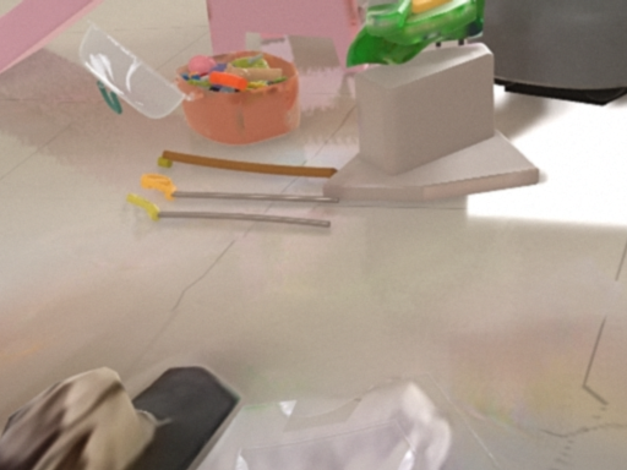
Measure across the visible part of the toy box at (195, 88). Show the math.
Real span ~ 54.3 cm
Edges: (87, 69), (299, 108)
Span in pixels = sqrt((299 - 87)**2 + (108 - 69)**2) = 216 px
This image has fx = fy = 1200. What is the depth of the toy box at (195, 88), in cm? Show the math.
Distance = focal length * real span / span in pixels = 1200 * 54.3 / 216 = 301.7 cm
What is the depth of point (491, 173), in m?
2.52
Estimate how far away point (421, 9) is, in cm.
256.3
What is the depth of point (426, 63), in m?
2.63
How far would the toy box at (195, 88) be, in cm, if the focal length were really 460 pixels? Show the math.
Distance = focal length * real span / span in pixels = 460 * 54.3 / 216 = 115.6 cm
